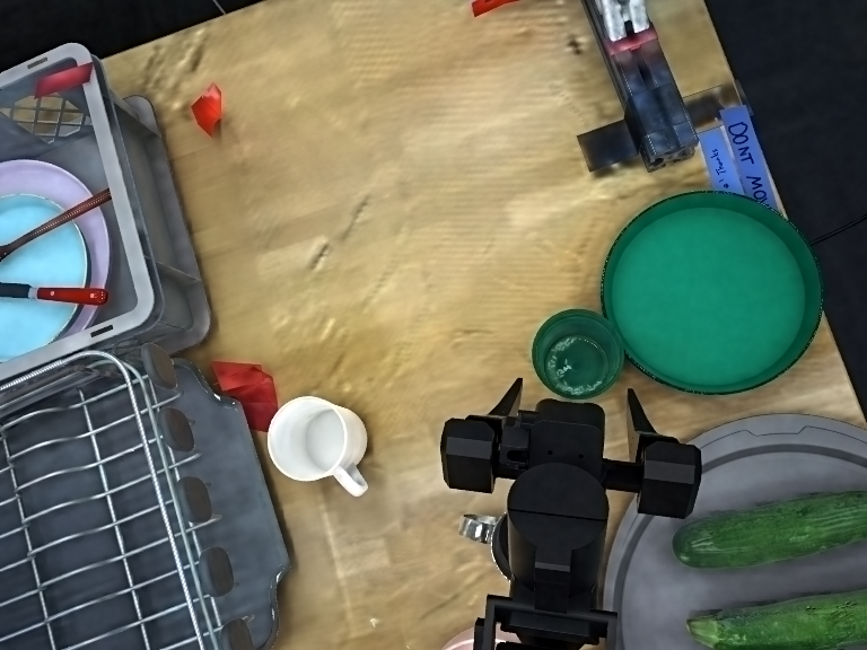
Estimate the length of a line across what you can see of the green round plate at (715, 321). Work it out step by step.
True size: about 18.6 cm
Endpoints: (663, 199), (763, 384)
Size in pixels = sqrt((763 - 663)^2 + (384 - 199)^2) = 210 px
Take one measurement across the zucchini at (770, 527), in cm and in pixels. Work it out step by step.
True size: about 4.4 cm
Endpoints: (766, 505), (777, 560)
Size in pixels = sqrt((777 - 766)^2 + (560 - 505)^2) = 56 px
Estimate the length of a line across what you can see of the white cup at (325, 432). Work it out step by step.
True size: about 6.7 cm
Endpoints: (312, 480), (333, 404)
Size in pixels = sqrt((333 - 312)^2 + (480 - 404)^2) = 79 px
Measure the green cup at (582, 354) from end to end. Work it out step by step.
True size: about 7.5 cm
Endpoints: (531, 354), (624, 354)
Size in pixels = 624 - 531 = 93 px
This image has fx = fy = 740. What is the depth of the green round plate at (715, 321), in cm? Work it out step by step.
Distance from the camera = focal length * true size / size in pixels = 740 * 18.6 / 210 = 65.5 cm
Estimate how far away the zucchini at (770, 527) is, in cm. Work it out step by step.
Distance from the camera = focal length * true size / size in pixels = 740 * 4.4 / 56 = 58.1 cm
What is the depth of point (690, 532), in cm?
62.0
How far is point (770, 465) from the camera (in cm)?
64.8
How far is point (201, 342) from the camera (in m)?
0.758
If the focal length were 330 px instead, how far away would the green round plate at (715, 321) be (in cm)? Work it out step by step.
Distance from the camera = focal length * true size / size in pixels = 330 * 18.6 / 210 = 29.2 cm
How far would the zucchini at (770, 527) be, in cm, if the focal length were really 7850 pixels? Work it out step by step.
Distance from the camera = focal length * true size / size in pixels = 7850 * 4.4 / 56 = 616.8 cm
